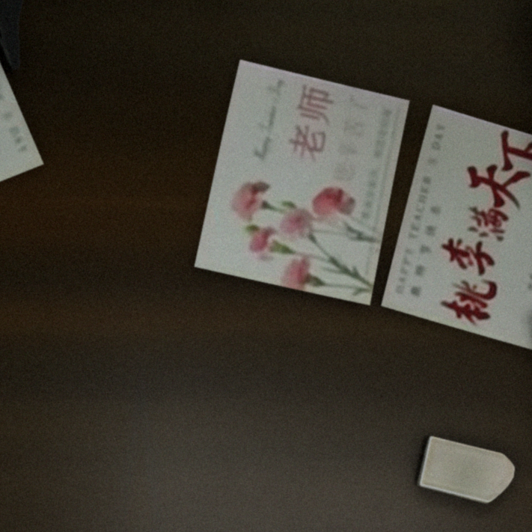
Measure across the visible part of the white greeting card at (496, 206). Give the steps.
True size ≈ 11.0 cm
Endpoints: (464, 330), (516, 130)
Size in the image = √((516 − 464)² + (330 − 130)²) = 207 px
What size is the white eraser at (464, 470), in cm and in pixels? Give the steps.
True size ≈ 4.6 cm
Endpoints: (422, 460), (510, 482)
Size in the image = √((510 − 422)² + (482 − 460)²) = 91 px
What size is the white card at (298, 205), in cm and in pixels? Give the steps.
True size ≈ 11.0 cm
Endpoints: (281, 286), (326, 80)
Size in the image = √((326 − 281)² + (286 − 80)²) = 211 px
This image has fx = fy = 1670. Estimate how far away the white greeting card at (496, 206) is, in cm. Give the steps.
Distance from the camera = focal length × true size ÷ size in the image = 1670 × 11.0 ÷ 207 = 88.7 cm
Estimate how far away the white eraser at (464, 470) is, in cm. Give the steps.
Distance from the camera = focal length × true size ÷ size in the image = 1670 × 4.6 ÷ 91 = 84.4 cm
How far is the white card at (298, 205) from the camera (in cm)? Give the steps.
Distance from the camera = focal length × true size ÷ size in the image = 1670 × 11.0 ÷ 211 = 87.1 cm
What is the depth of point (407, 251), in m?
0.852
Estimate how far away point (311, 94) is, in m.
0.858
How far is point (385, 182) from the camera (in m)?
0.857
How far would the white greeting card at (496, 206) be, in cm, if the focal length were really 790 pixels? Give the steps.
Distance from the camera = focal length × true size ÷ size in the image = 790 × 11.0 ÷ 207 = 42.0 cm
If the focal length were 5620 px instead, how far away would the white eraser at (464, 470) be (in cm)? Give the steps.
Distance from the camera = focal length × true size ÷ size in the image = 5620 × 4.6 ÷ 91 = 284.1 cm
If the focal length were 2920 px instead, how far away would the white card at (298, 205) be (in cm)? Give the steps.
Distance from the camera = focal length × true size ÷ size in the image = 2920 × 11.0 ÷ 211 = 152.2 cm
